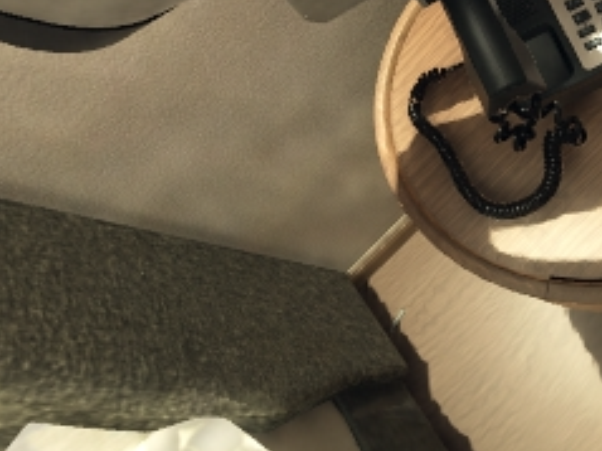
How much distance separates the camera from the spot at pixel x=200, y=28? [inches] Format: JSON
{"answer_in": 19.5}
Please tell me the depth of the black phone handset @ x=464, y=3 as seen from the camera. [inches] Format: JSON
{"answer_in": 11.9}
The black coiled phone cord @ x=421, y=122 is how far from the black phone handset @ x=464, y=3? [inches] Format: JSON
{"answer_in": 5.7}
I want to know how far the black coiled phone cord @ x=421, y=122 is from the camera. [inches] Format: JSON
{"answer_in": 17.2}
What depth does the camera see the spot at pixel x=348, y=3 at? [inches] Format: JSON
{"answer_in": 12.3}
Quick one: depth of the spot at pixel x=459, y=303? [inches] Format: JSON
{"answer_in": 36.9}
